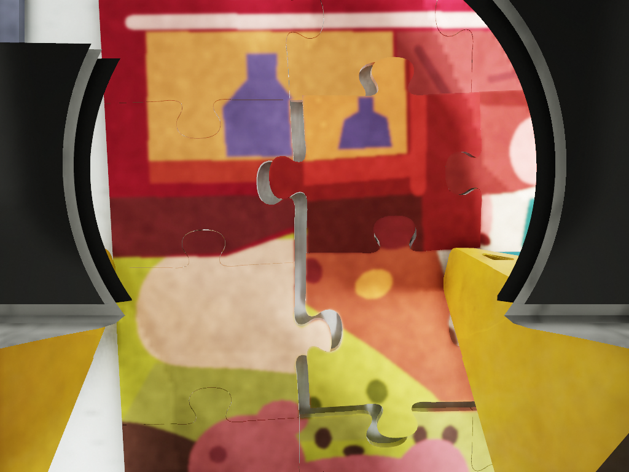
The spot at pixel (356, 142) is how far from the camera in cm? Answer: ~10.4 cm
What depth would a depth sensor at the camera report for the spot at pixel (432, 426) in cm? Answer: ~10.8 cm
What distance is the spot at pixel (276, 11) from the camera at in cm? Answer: ~10.1 cm
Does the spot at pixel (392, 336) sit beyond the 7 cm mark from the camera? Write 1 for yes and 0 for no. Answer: 1
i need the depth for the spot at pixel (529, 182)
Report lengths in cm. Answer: ~10.5 cm
